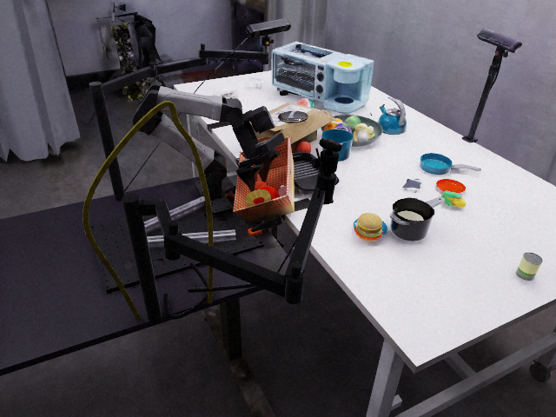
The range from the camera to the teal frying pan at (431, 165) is 166cm.
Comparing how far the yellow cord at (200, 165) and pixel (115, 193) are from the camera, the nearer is the yellow cord at (200, 165).
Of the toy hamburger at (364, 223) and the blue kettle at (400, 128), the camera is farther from the blue kettle.
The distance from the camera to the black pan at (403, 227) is 127cm.
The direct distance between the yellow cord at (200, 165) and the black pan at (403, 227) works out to 64cm.
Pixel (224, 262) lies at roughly 76cm from the camera.
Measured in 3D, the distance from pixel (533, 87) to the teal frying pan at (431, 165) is 82cm.
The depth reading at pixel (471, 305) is 110cm.
